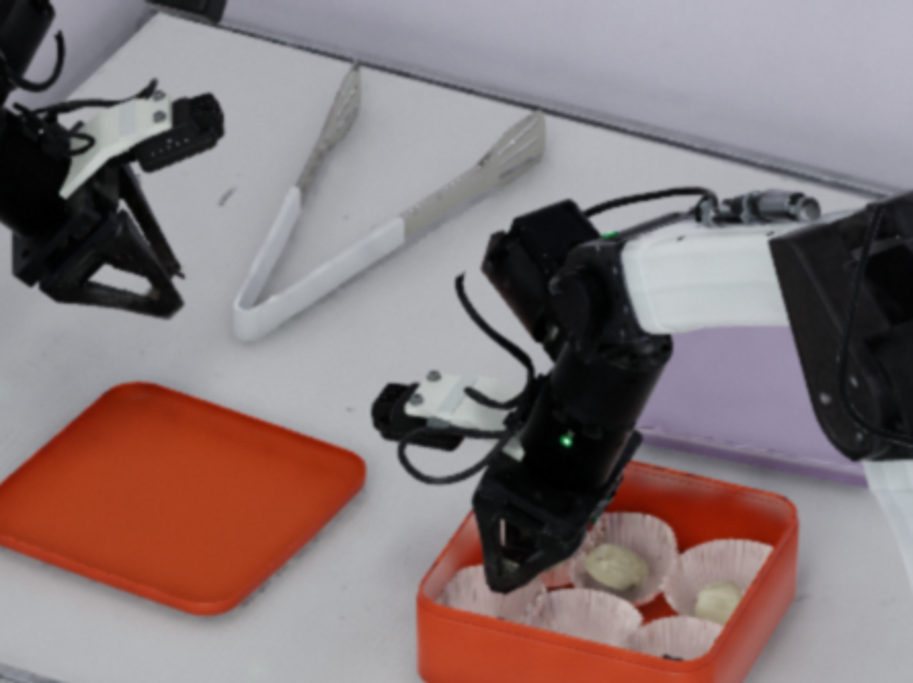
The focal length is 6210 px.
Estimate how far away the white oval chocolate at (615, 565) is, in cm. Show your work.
Physical size ≈ 3.8 cm
Edge pixels: (586, 556), (646, 576)
Apparent size = √((646 - 586)² + (576 - 556)²) = 63 px
Distance from the camera = focal length × physical size / apparent size = 6210 × 3.8 / 63 = 374.6 cm
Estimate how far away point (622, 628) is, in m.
3.665
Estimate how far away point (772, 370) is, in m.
3.910
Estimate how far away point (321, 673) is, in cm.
365.3
